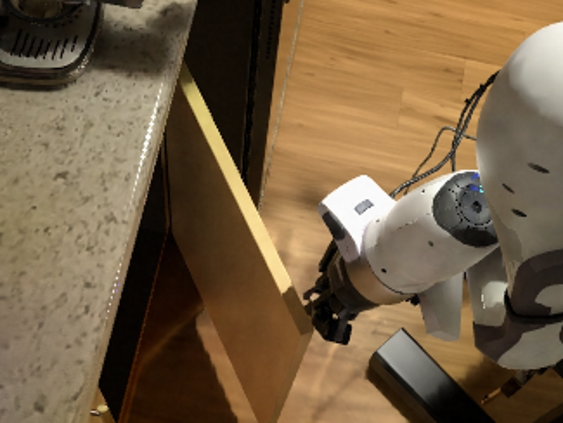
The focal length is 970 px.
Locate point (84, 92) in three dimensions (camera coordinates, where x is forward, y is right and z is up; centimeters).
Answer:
(100.5, -20.2, 12.1)

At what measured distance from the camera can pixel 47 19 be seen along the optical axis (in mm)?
968

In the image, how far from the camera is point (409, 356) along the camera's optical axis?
173.6 centimetres

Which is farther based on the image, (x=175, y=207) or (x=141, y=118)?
(x=175, y=207)

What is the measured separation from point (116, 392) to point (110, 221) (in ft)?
2.406

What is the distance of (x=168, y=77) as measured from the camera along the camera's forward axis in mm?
1023

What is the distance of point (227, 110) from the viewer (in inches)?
53.10

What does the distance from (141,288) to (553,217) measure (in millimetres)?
1104

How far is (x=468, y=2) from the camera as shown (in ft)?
7.016

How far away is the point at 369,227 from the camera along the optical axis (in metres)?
0.932

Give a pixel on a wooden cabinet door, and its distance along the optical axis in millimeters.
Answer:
(231, 281), 1346 millimeters

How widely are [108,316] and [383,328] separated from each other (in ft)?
3.239

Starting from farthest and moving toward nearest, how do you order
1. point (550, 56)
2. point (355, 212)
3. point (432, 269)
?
point (355, 212)
point (432, 269)
point (550, 56)

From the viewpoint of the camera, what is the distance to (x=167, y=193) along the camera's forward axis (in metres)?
1.614

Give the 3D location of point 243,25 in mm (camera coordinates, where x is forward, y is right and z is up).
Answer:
(1157, -45, 220)

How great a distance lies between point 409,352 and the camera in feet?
5.705

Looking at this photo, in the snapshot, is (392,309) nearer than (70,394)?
No

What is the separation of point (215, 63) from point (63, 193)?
1.169ft
